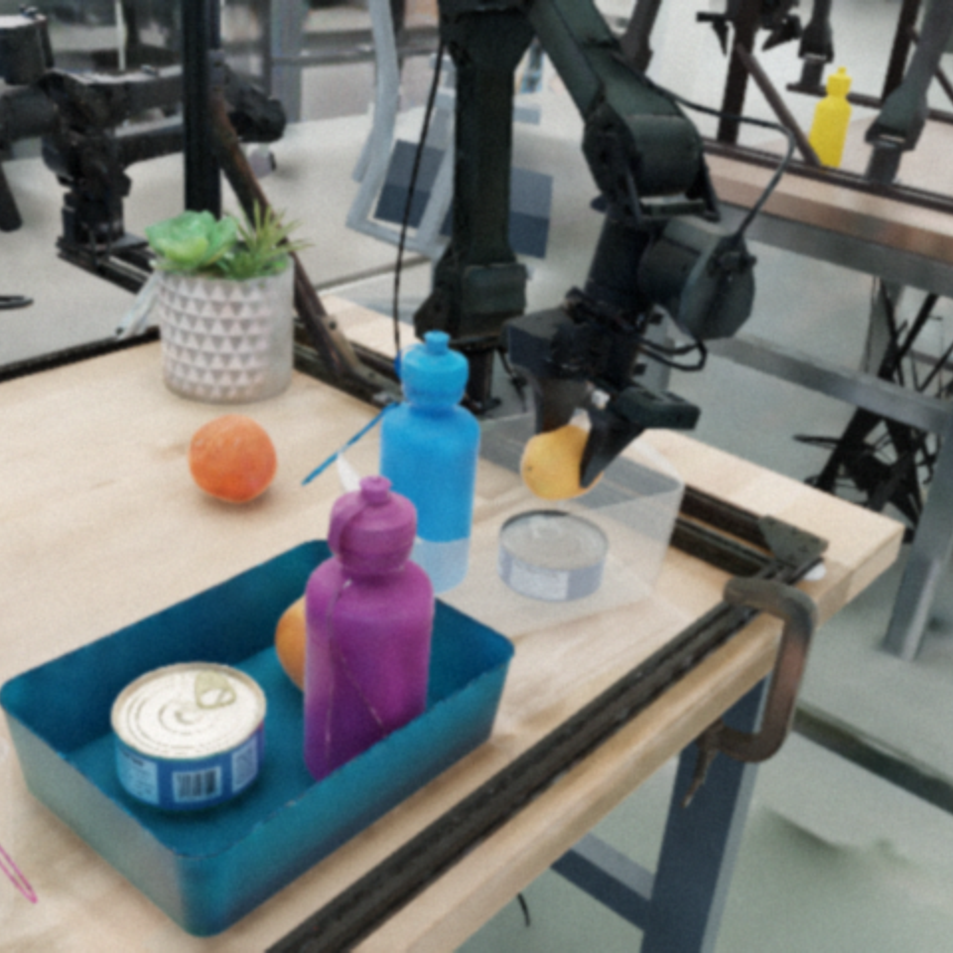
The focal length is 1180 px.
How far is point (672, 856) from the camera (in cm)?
126.3
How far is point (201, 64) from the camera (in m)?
1.193
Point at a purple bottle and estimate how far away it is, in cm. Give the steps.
Location: (352, 691)
Opposite edges: (306, 638), (430, 638)
Size in pixels = 430 - 306 = 124 px
Physical size ≈ 6.9 cm
Depth = focal length × physical size / size in pixels = 1180 × 6.9 / 124 = 65.7 cm
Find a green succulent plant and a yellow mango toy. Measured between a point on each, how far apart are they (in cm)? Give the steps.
Green succulent plant: at (201, 257), depth ≈ 113.1 cm
Yellow mango toy: at (541, 473), depth ≈ 90.4 cm
Offset across the image ≈ 38.1 cm
Depth offset = 113.1 - 90.4 = 22.7 cm
Distance = √(offset across the image² + depth offset²) = √(38.1² + 22.7²) = 44.3 cm
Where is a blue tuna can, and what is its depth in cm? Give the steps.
Location: (203, 743)
Opposite edges: (115, 738), (264, 738)
Size in pixels = 264 - 115 = 149 px
Physical size ≈ 8.2 cm
Depth = focal length × physical size / size in pixels = 1180 × 8.2 / 149 = 64.9 cm
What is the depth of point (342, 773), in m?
0.628
